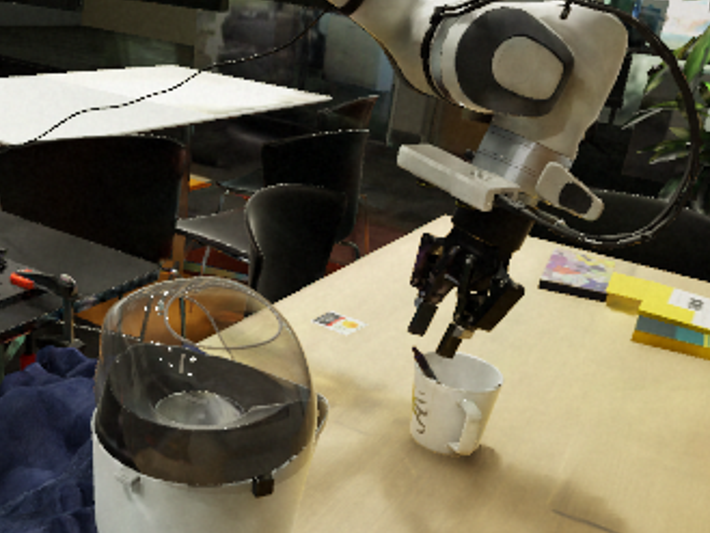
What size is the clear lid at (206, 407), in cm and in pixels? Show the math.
Actual span ≈ 14.0 cm
Edges: (206, 276), (206, 493)
Span in pixels = 493 − 276 = 217 px
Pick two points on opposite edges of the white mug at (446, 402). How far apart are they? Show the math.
Actual span ≈ 8.5 cm
Edges: (412, 400), (494, 406)
Span in pixels = √((494 − 412)² + (406 − 400)²) = 82 px
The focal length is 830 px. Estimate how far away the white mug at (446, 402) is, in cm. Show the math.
Depth = focal length × actual span / span in pixels = 830 × 8.5 / 82 = 86.0 cm
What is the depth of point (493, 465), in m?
0.895
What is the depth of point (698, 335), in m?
1.244
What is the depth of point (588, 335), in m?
1.254
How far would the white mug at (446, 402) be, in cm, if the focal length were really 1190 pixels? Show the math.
Depth = focal length × actual span / span in pixels = 1190 × 8.5 / 82 = 123.4 cm
